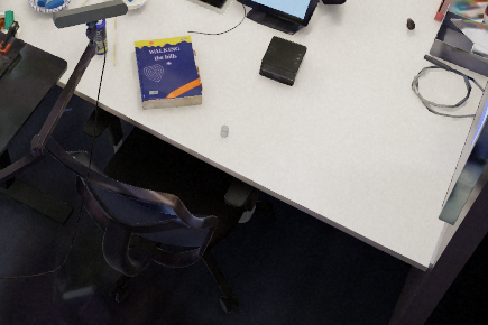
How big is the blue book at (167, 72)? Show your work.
True size ≈ 18.7 cm
Edge pixels: (139, 76), (198, 69)
Size in pixels = sqrt((198 - 139)^2 + (76 - 69)^2) = 59 px
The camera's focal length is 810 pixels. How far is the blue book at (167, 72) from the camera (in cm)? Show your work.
Depth = focal length * true size / size in pixels = 810 * 18.7 / 59 = 256.7 cm
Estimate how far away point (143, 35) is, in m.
2.676
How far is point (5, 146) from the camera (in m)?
2.220
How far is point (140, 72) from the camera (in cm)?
252.5
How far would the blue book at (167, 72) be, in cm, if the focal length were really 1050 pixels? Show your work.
Depth = focal length * true size / size in pixels = 1050 * 18.7 / 59 = 332.8 cm
